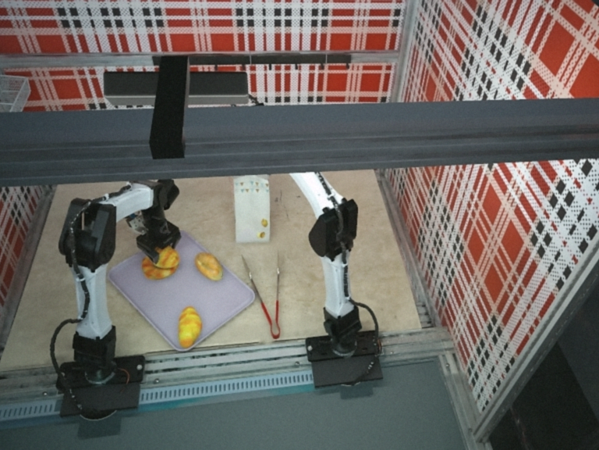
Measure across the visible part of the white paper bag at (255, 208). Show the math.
Real size ≈ 10.5 cm
Endpoints: (234, 209), (269, 208)
Size in the image = √((269 - 234)² + (209 - 208)²) = 35 px
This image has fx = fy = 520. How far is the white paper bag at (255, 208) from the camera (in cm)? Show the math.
Depth = focal length · real size / size in the image = 520 · 10.5 / 35 = 156.0 cm
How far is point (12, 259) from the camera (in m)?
1.544
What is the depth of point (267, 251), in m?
1.628
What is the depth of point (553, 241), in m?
0.931
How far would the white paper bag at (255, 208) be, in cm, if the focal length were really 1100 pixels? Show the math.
Depth = focal length · real size / size in the image = 1100 · 10.5 / 35 = 330.0 cm
